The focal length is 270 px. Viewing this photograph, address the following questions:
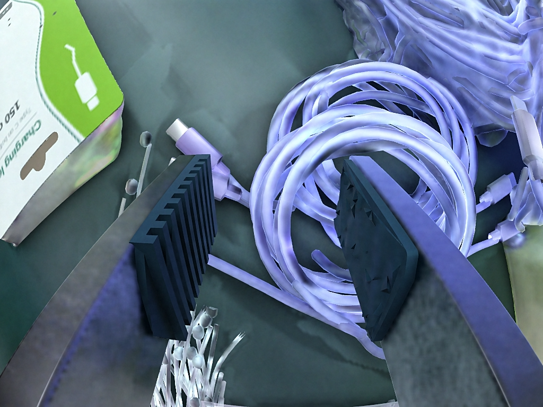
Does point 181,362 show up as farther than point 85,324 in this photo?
Yes

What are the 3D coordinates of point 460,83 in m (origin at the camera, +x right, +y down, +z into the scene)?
(0.081, -0.051, 0.089)

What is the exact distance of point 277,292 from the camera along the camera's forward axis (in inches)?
3.84

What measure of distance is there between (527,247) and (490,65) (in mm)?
93

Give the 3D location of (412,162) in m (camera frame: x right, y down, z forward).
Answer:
(0.051, -0.015, 0.088)

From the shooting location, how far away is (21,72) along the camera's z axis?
3.56 inches

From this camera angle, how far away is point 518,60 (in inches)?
2.61

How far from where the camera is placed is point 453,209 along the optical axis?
8.3 cm

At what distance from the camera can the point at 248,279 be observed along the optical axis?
99 mm

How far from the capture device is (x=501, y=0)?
0.070 m

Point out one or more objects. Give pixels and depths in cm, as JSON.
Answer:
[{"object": "coiled purple cable", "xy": [369, 122], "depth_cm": 8.3}]

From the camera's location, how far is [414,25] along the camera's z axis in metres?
0.084

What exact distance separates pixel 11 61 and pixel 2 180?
0.074 m

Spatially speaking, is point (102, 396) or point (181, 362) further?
point (181, 362)

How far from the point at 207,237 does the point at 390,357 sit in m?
0.051

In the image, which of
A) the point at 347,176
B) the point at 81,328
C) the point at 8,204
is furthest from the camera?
the point at 8,204

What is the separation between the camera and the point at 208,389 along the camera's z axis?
108 mm
